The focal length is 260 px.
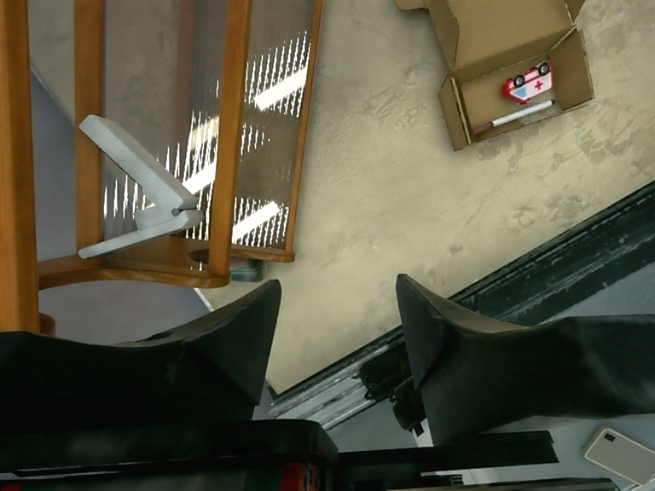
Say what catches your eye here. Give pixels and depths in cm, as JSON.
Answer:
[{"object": "phone", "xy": [603, 451], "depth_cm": 43.7}, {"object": "toy ambulance", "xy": [544, 73], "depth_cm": 33.8}, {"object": "brown cardboard box", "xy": [485, 47], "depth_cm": 32.5}]

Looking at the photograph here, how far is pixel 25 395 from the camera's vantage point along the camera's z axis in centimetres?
4.2

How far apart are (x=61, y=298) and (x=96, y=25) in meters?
0.277

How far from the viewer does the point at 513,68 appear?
0.364 metres

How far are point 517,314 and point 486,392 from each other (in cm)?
48.4

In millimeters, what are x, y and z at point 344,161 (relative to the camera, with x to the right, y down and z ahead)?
(33, -132, 414)

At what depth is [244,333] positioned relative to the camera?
10.5 cm

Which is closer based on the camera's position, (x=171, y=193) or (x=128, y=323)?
(x=171, y=193)

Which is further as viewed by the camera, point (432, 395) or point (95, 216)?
point (95, 216)

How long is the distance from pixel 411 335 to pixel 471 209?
0.367 meters

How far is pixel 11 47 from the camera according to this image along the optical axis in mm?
135

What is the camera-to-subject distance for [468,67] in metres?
0.335

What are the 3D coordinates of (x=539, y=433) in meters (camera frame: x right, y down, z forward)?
(0.057, 0.050, 0.063)

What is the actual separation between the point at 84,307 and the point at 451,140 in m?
0.531

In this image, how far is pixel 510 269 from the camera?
1.397 ft

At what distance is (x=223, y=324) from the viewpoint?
0.092m

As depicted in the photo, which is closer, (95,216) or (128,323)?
(95,216)

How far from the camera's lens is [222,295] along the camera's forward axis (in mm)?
471
